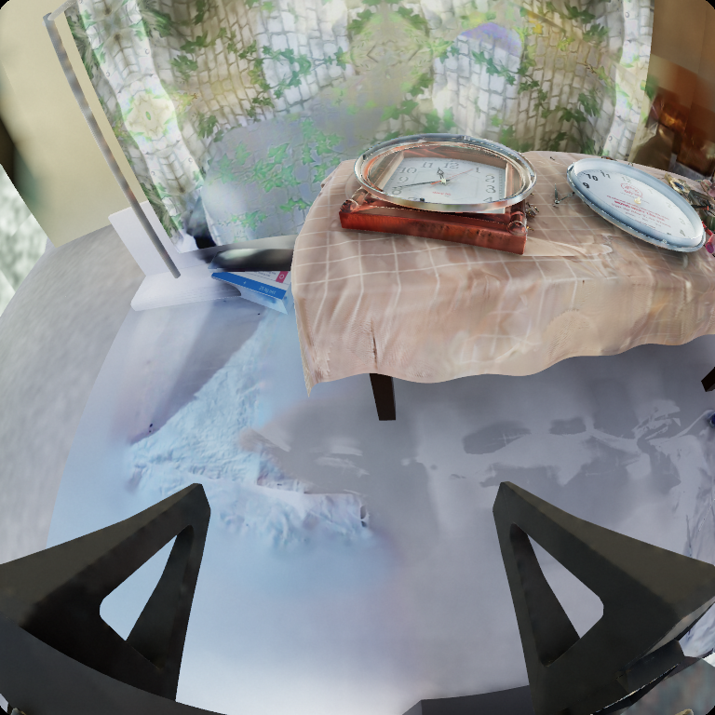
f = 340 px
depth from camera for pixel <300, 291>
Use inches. Around 16.2 in
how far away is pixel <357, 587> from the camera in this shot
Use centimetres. Around 59.6 cm
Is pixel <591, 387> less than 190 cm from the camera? Yep
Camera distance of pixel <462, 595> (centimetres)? Around 55.5 cm
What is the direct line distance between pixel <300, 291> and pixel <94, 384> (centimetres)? Around 111.9 cm
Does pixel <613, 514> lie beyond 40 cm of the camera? Yep
